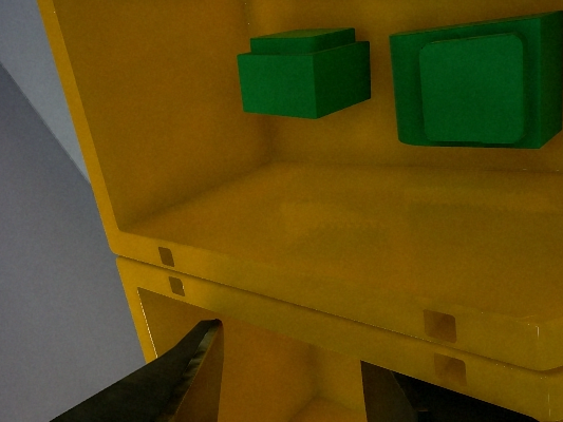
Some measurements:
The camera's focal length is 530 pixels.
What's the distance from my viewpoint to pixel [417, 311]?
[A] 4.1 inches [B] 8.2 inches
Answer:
A
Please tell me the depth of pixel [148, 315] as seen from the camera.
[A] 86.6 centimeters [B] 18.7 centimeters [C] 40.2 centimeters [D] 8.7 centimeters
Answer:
B
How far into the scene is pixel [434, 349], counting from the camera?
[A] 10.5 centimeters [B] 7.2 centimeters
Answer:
A
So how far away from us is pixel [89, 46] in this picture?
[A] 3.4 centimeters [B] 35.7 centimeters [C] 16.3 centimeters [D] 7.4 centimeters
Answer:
C
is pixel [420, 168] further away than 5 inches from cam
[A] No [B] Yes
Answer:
B
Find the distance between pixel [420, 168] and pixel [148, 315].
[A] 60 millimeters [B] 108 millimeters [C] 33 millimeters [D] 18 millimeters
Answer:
B
